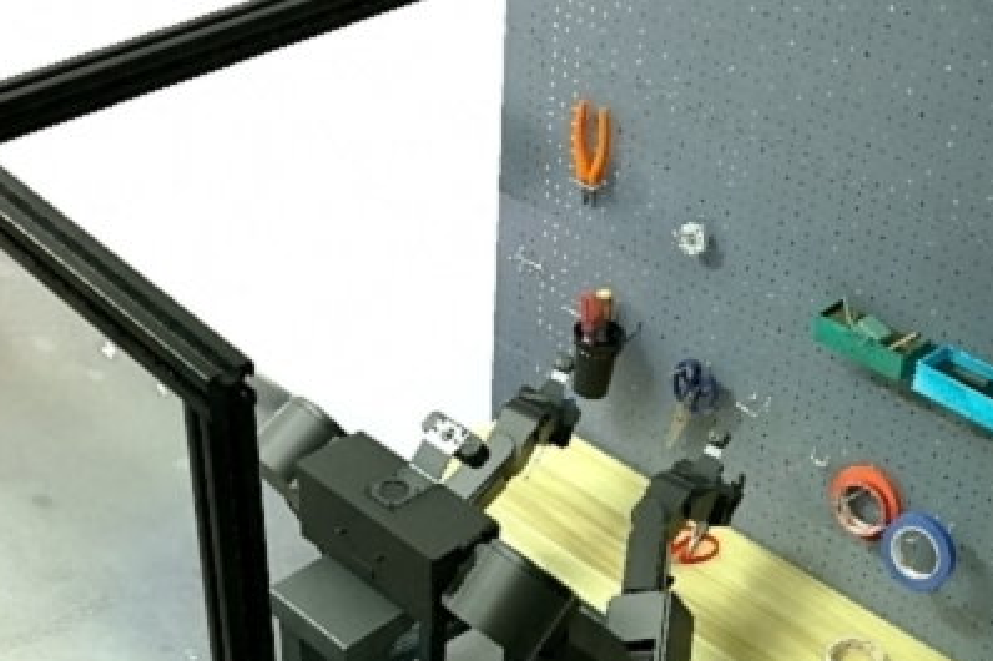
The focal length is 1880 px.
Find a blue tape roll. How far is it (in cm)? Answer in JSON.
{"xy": [891, 530], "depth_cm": 268.8}
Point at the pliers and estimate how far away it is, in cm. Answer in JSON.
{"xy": [597, 170], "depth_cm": 287.6}
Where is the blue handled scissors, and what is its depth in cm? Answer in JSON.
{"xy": [679, 417], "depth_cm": 296.2}
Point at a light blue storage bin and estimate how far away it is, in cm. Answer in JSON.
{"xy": [936, 372], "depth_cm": 249.9}
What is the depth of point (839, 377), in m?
2.726
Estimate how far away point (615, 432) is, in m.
3.156
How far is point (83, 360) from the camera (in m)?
4.531
